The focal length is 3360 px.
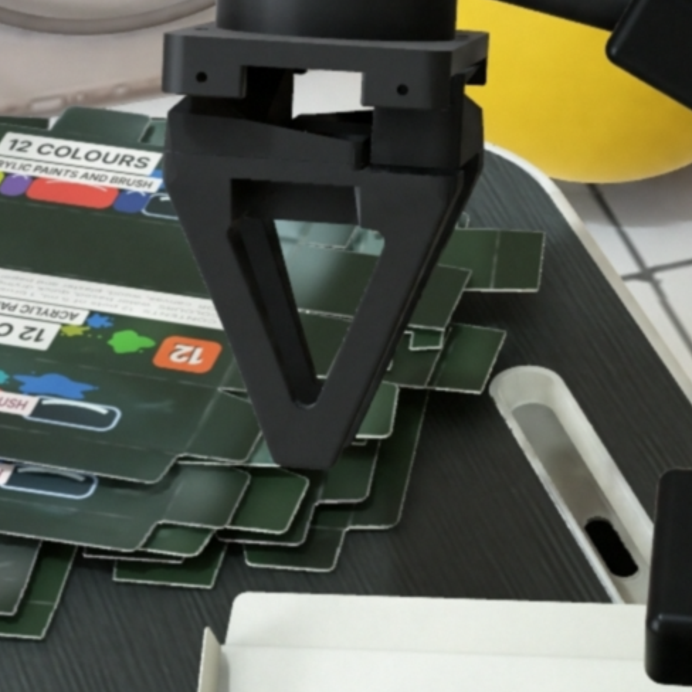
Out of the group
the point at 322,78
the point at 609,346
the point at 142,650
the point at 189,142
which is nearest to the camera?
the point at 189,142

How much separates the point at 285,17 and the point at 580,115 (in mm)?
659

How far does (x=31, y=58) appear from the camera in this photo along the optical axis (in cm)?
155.4

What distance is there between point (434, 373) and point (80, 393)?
0.101 meters

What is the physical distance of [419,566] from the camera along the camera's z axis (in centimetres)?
91.0

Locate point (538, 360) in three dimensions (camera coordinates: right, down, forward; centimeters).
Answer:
(5.6, 0.4, 98.4)

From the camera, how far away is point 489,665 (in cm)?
80.5

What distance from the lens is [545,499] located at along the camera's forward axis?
0.931 meters

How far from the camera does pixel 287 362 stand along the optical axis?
0.819 metres

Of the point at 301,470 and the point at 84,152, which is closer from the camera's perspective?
the point at 301,470

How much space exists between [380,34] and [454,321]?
245mm

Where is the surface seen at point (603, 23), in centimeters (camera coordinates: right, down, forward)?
(6.0, -7.5, 77.9)

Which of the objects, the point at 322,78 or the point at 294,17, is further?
the point at 322,78

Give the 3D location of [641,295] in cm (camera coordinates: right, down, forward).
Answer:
(12.7, -2.2, 144.2)

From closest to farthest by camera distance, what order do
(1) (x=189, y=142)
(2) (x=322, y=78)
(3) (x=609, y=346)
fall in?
(1) (x=189, y=142) → (3) (x=609, y=346) → (2) (x=322, y=78)

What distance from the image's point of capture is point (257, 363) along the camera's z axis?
0.783 m

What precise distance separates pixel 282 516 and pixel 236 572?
0.065 ft

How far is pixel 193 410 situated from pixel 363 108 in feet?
2.119

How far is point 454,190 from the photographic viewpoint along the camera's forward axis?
75.9 centimetres

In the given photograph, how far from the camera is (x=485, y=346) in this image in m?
0.971

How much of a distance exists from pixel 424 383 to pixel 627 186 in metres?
0.572

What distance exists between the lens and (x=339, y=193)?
0.767 m

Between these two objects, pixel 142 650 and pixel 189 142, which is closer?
pixel 189 142
